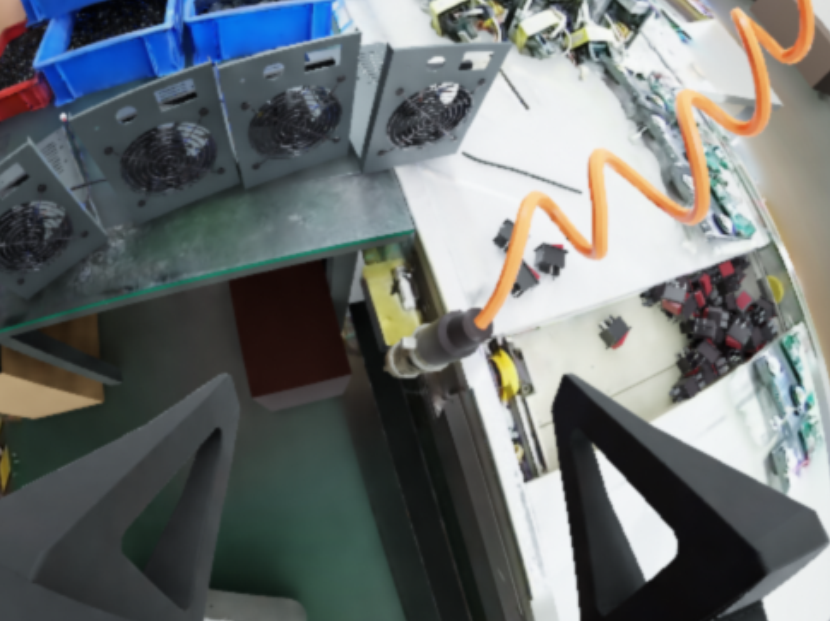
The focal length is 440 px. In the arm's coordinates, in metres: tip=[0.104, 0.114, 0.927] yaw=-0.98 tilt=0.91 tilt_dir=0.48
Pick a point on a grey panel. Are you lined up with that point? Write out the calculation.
Grey panel: at (291, 120)
Where the gripper would land if it went straight down: (329, 437)
Gap right in the picture ≈ -0.063 m
Gap up in the picture ≈ 0.252 m
Picture right, in the arm's axes = (cos(yaw), sin(yaw)) = (cos(-0.98), sin(-0.98)) = (0.557, -0.830)
Picture up, in the arm's axes = (-sin(yaw), cos(yaw)) = (0.830, 0.557)
Move = gap right × picture right + gap up × picture up = -0.063 × (0.557, -0.830) + 0.252 × (0.830, 0.557) = (0.174, 0.193) m
Goal = tip + move = (0.104, 0.114) + (0.174, 0.193) = (0.278, 0.307) m
Length of the move = √(0.174² + 0.193²) = 0.260 m
Lined up (within 0.02 m)? 0.260 ≥ 0.02, so no
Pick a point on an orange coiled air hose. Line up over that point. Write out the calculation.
Orange coiled air hose: at (539, 201)
Where the gripper would land if it went straight down: (329, 437)
Gap right in the picture ≈ 0.102 m
Gap up in the picture ≈ 0.125 m
Picture right, in the arm's axes = (cos(yaw), sin(yaw)) = (cos(-0.98), sin(-0.98)) = (0.557, -0.830)
Picture up, in the arm's axes = (-sin(yaw), cos(yaw)) = (0.830, 0.557)
Move = gap right × picture right + gap up × picture up = 0.102 × (0.557, -0.830) + 0.125 × (0.830, 0.557) = (0.161, -0.015) m
Goal = tip + move = (0.104, 0.114) + (0.161, -0.015) = (0.265, 0.099) m
Length of the move = √(0.161² + (-0.015)²) = 0.162 m
Lined up before moving (within 0.02 m)? 0.162 ≥ 0.02, so no
